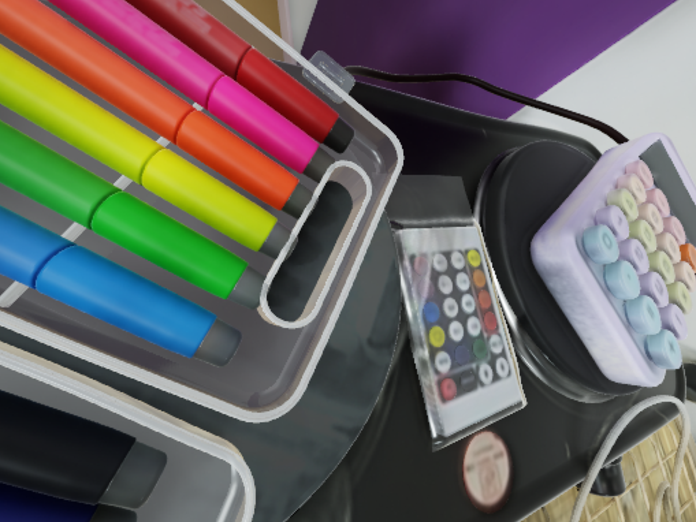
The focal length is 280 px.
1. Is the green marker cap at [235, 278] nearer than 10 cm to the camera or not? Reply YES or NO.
YES.
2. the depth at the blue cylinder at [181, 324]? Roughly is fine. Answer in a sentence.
The camera is 6 cm from the blue cylinder at [181, 324].
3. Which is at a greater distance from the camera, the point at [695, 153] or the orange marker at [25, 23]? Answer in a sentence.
The point at [695, 153] is more distant.
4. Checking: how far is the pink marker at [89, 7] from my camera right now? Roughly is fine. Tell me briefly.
7 cm from the camera.
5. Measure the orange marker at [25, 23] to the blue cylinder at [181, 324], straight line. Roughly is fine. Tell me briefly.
Roughly 8 cm in a straight line.
